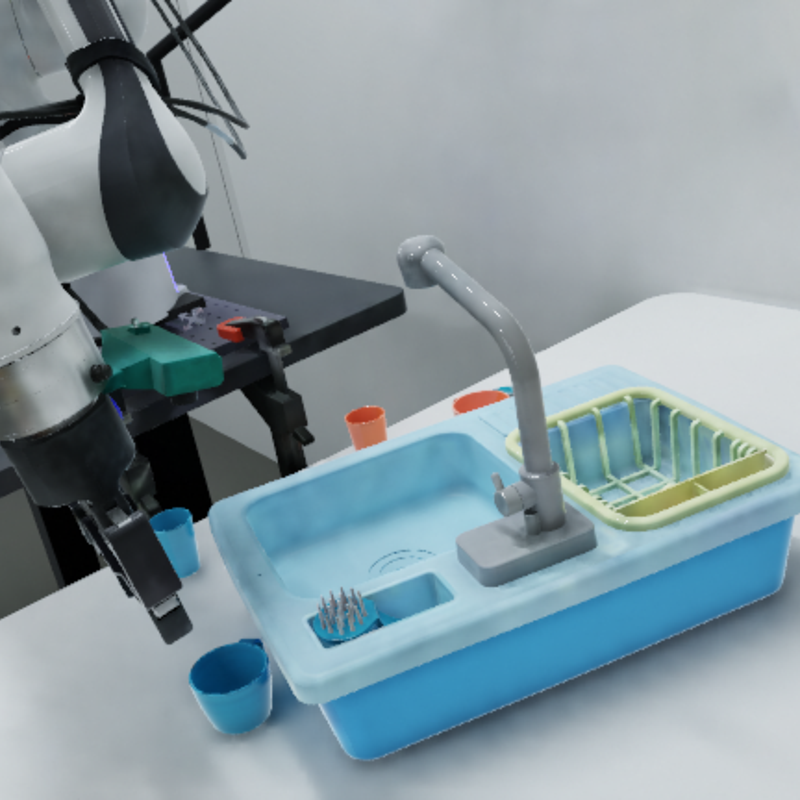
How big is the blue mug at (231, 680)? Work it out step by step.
Real size ≈ 6.5 cm
Edge pixels: (220, 646), (248, 731)
Size in the image = sqrt((248 - 220)^2 + (731 - 646)^2) = 89 px
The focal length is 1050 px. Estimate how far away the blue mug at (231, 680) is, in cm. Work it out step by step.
Depth = focal length * real size / size in the image = 1050 * 6.5 / 89 = 76.7 cm
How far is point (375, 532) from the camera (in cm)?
86.6
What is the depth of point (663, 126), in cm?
125.1
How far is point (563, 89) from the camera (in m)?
1.360
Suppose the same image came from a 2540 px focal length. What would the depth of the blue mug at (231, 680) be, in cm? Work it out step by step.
Depth = focal length * real size / size in the image = 2540 * 6.5 / 89 = 185.5 cm
